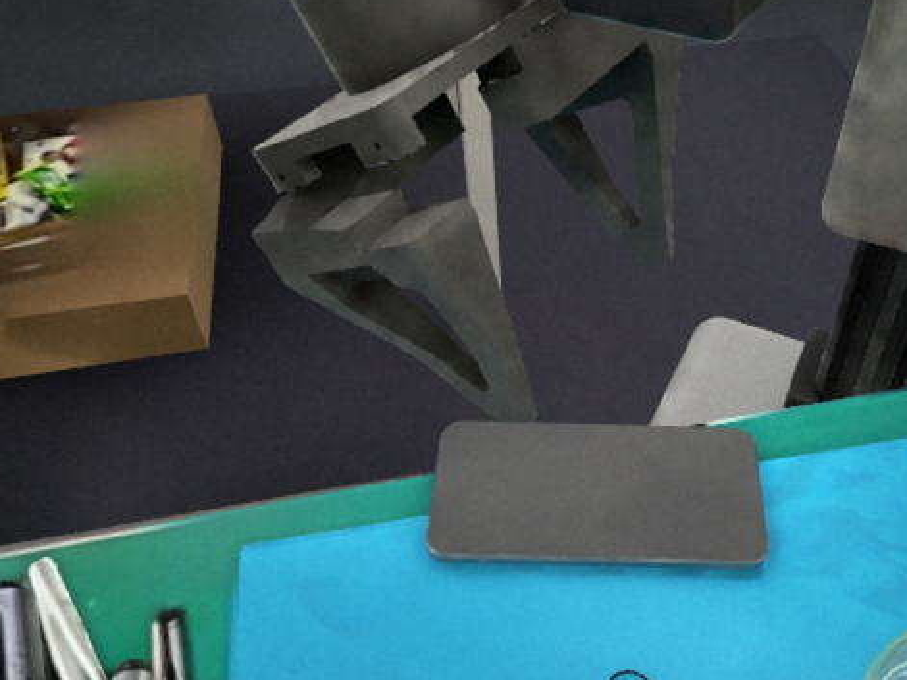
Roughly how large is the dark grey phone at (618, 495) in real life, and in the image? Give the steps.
Physical size ≈ 15.0 cm
Edge pixels: (431, 491), (762, 499)
Apparent size = √((762 − 431)² + (499 − 491)²) = 331 px
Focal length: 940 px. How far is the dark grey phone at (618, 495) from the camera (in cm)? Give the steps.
Depth = focal length × physical size ÷ apparent size = 940 × 15.0 ÷ 331 = 42.6 cm
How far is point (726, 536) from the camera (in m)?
0.413
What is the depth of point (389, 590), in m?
0.401
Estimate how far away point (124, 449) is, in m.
1.400
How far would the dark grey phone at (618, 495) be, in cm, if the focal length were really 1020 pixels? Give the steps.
Depth = focal length × physical size ÷ apparent size = 1020 × 15.0 ÷ 331 = 46.2 cm
